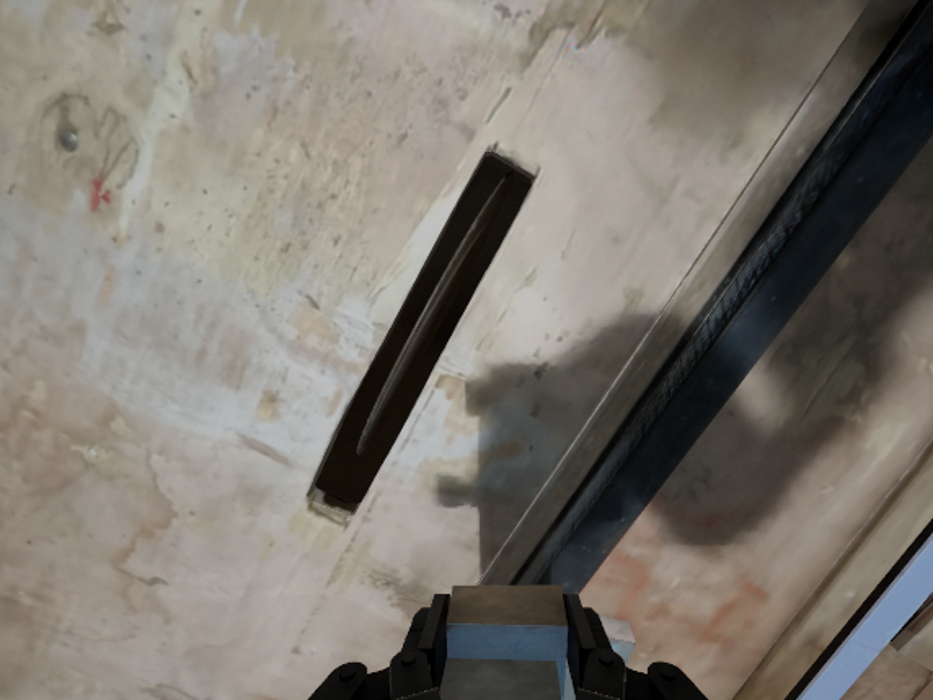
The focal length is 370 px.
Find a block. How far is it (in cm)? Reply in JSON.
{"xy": [488, 637], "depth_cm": 15.5}
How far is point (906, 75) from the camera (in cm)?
21.5
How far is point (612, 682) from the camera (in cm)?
11.6
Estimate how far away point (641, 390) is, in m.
0.285
